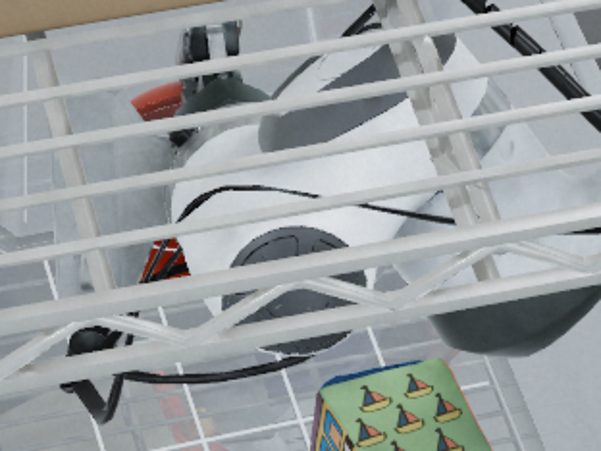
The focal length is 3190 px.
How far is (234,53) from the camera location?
1746 millimetres

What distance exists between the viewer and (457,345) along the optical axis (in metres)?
1.60

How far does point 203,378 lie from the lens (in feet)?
5.39

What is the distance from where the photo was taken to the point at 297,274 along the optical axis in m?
0.90

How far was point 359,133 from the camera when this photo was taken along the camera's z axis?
60.35 inches

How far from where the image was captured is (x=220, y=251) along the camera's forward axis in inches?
59.91

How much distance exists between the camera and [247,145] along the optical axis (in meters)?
1.60

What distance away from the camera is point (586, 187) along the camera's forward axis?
1592 mm

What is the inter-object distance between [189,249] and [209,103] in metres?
0.15

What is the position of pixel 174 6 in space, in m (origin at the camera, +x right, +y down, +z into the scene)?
(-0.038, -0.066, 0.967)

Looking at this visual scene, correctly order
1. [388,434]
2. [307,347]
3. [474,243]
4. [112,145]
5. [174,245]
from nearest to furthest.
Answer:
[474,243] → [307,347] → [112,145] → [388,434] → [174,245]

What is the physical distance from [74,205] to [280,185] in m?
0.61

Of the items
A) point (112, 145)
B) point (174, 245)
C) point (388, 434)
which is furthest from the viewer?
point (174, 245)

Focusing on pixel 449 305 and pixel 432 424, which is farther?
pixel 432 424

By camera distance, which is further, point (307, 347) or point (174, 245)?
point (174, 245)

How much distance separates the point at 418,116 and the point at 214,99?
723mm

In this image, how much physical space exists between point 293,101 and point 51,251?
9.1 cm

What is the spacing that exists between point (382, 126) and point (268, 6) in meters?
0.56

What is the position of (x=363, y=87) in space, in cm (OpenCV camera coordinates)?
(1.9, -4.1, 95.2)

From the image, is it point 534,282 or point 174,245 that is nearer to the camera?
point 534,282

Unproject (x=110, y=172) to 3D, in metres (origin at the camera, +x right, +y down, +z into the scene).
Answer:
(-0.099, -0.028, 1.661)

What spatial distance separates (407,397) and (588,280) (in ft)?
2.81

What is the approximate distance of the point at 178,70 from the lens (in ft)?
3.13
